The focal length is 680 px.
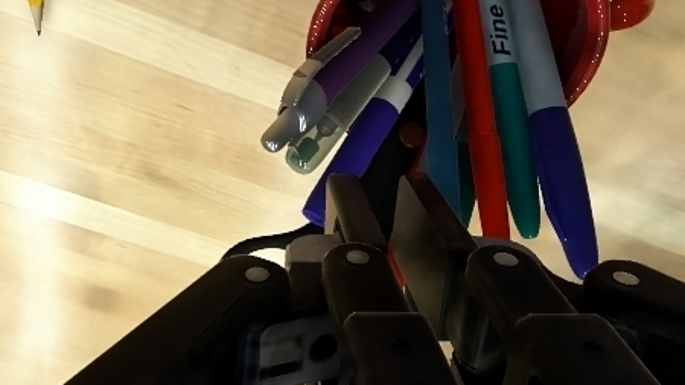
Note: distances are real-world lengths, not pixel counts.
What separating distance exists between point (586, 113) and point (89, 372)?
303mm

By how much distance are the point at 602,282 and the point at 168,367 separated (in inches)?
2.92

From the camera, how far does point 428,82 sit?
0.743 feet

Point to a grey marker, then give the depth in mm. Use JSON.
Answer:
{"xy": [538, 50], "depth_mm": 234}

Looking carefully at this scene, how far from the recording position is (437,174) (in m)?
0.217

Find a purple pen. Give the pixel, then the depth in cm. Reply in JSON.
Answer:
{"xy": [361, 49], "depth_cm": 22.2}

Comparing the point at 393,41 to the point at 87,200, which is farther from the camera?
the point at 87,200

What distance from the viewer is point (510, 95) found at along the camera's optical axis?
0.233m

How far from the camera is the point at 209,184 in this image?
372 millimetres

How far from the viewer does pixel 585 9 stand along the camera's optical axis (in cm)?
21.8

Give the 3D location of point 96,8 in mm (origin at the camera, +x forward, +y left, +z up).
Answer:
(293, 112, 84)

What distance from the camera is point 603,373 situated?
95 millimetres

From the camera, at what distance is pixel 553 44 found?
0.246 m

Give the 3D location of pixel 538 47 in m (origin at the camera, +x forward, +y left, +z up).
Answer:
(0.235, -0.062, 0.047)

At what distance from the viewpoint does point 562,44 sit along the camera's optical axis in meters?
0.240

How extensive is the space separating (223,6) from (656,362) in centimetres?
22.5
